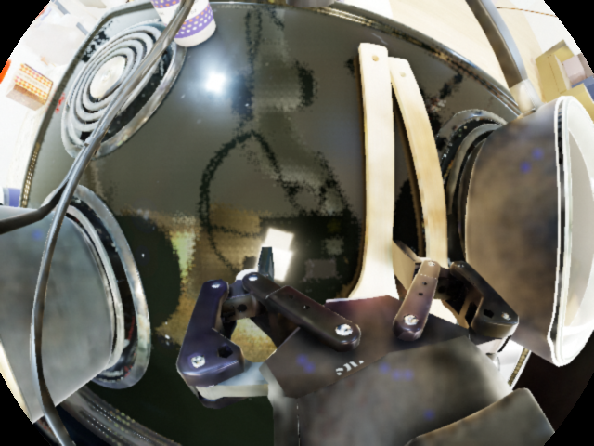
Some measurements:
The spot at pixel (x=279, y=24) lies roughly 0.218 m from the fingertips.
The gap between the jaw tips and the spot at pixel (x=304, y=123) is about 0.098 m.
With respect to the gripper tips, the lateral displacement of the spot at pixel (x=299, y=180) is 0.024 m to the left.
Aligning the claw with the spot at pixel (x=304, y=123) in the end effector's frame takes 0.019 m to the left and 0.093 m up.
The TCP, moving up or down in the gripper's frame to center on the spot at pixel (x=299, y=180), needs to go 0.050 m up.
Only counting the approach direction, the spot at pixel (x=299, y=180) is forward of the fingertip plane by 0.009 m.
